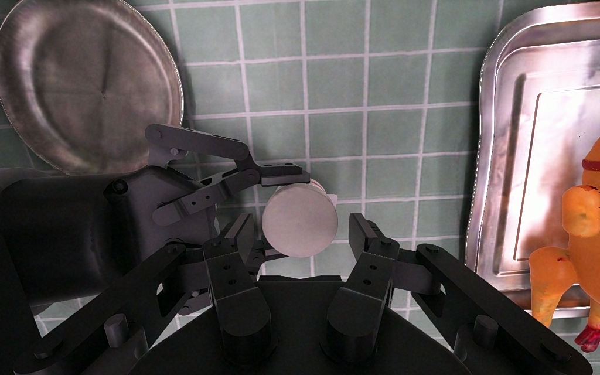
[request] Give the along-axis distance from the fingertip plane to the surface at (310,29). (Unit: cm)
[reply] Estimated 5.4cm.
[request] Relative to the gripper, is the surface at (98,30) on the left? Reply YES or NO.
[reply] YES
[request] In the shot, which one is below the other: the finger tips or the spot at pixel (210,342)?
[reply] In the shot, the spot at pixel (210,342) is below the finger tips.
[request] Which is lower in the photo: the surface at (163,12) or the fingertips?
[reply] The fingertips are lower in the photo.
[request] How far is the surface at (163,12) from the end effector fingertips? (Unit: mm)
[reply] 185mm in a straight line.
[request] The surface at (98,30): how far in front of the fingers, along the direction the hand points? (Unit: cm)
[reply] It's 5.2cm.
